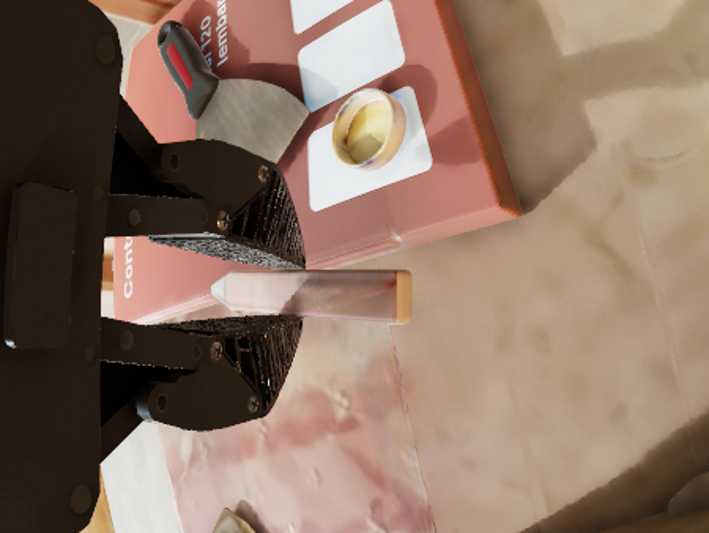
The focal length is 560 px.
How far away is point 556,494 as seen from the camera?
0.212 metres

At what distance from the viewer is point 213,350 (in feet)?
0.445

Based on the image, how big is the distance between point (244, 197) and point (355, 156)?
12.6 centimetres

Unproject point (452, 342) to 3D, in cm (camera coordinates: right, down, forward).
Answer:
(4.5, 3.5, 25.2)

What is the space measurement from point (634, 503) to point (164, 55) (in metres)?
0.415

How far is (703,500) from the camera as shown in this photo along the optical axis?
6.01 inches

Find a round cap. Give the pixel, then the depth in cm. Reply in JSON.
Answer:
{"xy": [363, 120], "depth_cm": 26.7}

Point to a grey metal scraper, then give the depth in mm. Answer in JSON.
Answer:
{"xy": [218, 114], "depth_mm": 343}

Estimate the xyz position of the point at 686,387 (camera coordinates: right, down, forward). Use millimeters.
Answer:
(123, 46, 181)

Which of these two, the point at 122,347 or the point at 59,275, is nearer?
the point at 59,275

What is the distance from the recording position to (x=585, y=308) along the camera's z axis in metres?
0.211

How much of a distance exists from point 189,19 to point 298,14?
0.474 feet

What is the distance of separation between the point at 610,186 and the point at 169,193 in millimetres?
167

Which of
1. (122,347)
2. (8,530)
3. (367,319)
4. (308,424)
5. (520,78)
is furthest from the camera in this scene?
(308,424)

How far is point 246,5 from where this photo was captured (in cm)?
35.8

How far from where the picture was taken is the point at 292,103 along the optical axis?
11.60 inches

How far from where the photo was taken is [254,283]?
22.1 cm

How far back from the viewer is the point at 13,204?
0.065 meters

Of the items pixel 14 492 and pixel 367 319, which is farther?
pixel 367 319
